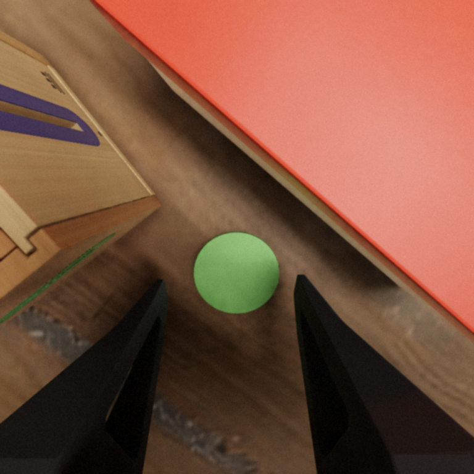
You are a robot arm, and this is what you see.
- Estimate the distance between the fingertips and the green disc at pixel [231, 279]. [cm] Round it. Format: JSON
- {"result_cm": 2}
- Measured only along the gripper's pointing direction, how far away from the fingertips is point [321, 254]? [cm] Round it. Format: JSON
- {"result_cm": 2}
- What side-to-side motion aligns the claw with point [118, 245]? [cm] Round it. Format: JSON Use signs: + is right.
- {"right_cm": -6}
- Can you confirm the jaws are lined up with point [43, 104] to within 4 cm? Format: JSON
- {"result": false}
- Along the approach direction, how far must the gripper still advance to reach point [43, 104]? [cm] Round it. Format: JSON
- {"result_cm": 2}
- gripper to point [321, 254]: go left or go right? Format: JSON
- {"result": "right"}
